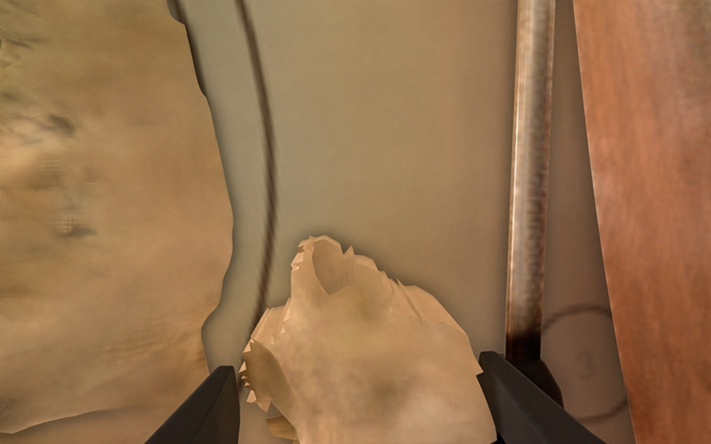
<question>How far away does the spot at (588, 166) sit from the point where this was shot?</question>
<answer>13.7 centimeters</answer>
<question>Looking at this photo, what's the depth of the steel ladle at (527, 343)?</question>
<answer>12.8 centimeters</answer>
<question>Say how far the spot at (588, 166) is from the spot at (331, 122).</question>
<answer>6.2 centimeters</answer>
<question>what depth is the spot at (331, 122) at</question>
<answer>13.5 centimeters</answer>
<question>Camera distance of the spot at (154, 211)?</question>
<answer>11.7 centimeters</answer>
